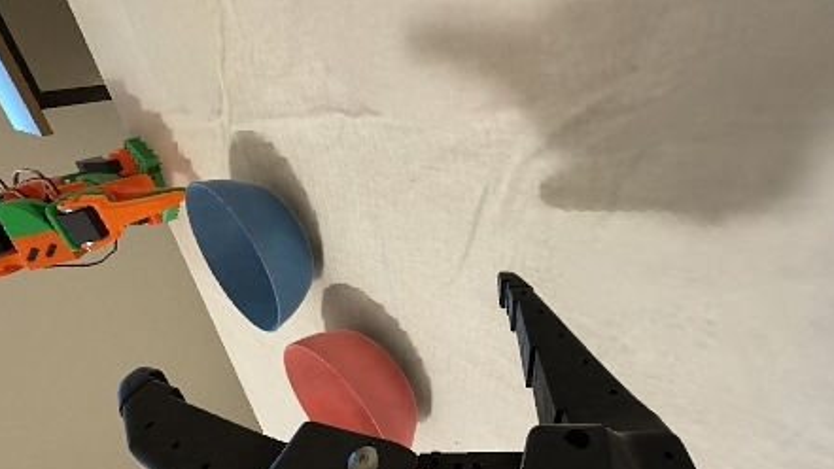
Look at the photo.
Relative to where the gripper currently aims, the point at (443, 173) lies 0.7 cm left and 1.4 cm up.
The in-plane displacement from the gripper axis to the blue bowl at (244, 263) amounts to 19.1 cm left and 12.3 cm down.
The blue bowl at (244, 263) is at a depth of 34.7 cm.
